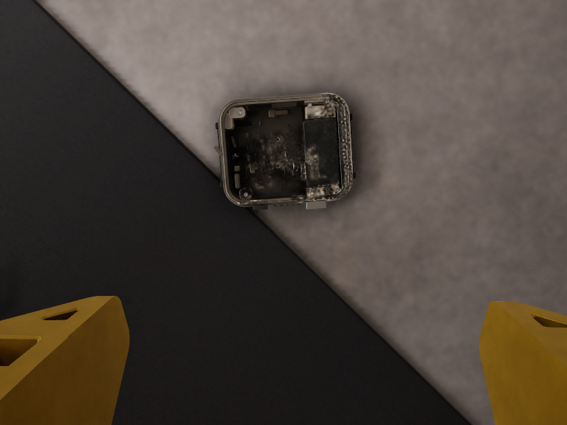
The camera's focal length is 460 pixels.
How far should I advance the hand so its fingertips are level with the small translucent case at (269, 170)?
0.071m more.
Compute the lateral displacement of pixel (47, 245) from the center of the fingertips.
0.093m left, roughly.
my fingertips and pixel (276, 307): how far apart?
I'd put it at 0.072m.
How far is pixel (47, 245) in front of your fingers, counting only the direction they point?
Something like 0.061m.
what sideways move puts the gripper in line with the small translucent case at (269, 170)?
I'd say 0.012m left.
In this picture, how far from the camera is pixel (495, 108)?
That's 0.158m.
